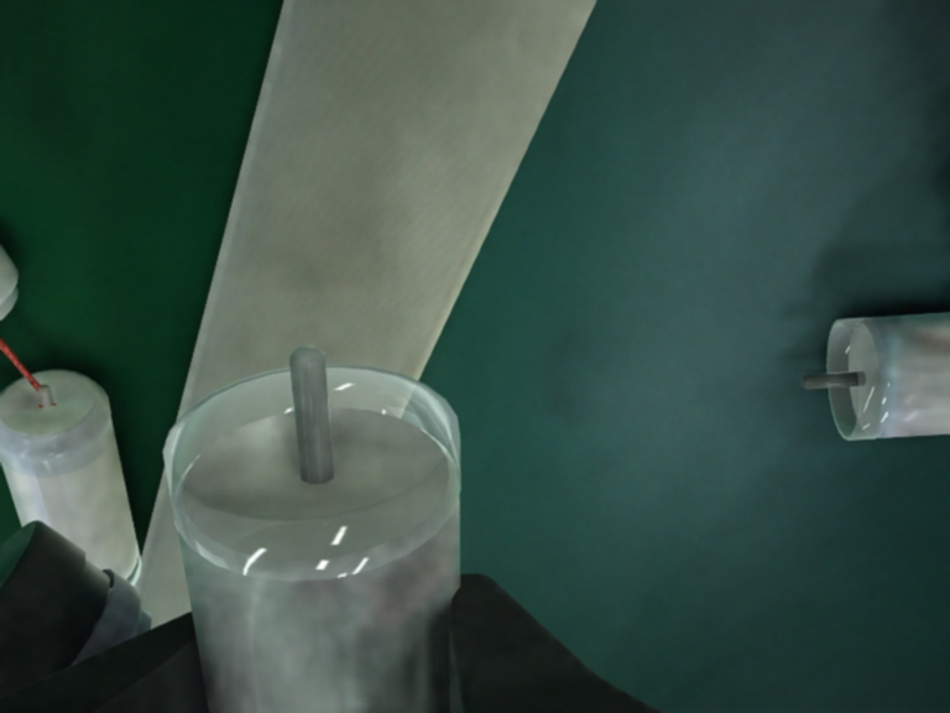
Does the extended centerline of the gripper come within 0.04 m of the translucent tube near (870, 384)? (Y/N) N
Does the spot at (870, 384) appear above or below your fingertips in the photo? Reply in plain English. In the photo, the spot at (870, 384) is above the fingertips.
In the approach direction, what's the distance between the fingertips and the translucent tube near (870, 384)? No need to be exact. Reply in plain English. Depth-wise, along the approach, the translucent tube near (870, 384) lies in front of the fingers by 0.08 m.
